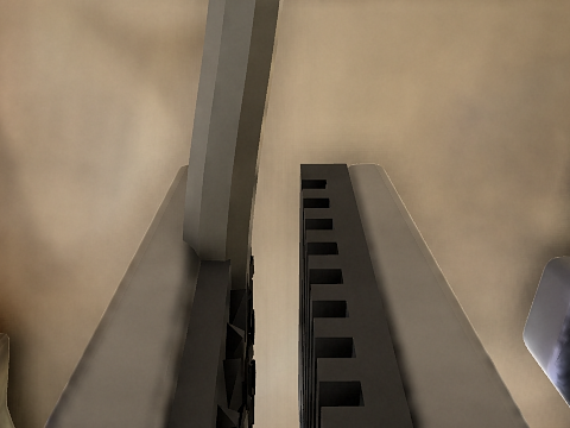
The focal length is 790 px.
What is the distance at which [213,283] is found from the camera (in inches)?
1.93

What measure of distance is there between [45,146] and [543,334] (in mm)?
60

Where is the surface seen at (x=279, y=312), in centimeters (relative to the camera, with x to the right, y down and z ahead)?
(-0.1, 1.2, 9.5)

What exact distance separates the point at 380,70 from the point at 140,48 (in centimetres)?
2.7

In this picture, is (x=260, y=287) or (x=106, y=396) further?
(x=260, y=287)

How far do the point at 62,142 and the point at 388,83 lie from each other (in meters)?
0.04

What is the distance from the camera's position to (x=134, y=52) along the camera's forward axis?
0.09 m

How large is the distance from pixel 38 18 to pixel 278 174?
0.03 meters

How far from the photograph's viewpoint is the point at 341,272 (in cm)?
4.9

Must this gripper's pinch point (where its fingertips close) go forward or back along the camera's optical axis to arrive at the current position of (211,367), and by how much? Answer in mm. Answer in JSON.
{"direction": "back", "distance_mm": 32}

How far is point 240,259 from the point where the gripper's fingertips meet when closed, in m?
0.02

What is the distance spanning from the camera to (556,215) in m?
0.09

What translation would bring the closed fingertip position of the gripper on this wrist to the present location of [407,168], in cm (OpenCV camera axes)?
(1.5, -1.2, 1.8)

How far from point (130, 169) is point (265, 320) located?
0.02 meters

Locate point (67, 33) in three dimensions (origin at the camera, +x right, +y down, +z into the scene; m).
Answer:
(-0.025, -0.020, 0.088)

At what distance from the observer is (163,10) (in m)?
0.09

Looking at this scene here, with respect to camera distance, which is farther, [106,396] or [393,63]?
[393,63]

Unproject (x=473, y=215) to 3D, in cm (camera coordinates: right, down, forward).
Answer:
(2.2, 0.0, 9.2)

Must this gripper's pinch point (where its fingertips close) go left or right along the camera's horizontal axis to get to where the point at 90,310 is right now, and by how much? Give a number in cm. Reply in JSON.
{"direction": "left", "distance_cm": 2.3}

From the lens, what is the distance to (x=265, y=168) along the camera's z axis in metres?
0.09

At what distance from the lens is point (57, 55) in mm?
89

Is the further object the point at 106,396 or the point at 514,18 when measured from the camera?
the point at 514,18

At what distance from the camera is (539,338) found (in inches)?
3.31

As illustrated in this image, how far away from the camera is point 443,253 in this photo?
9.3 cm

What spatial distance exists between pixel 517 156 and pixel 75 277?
5.4cm
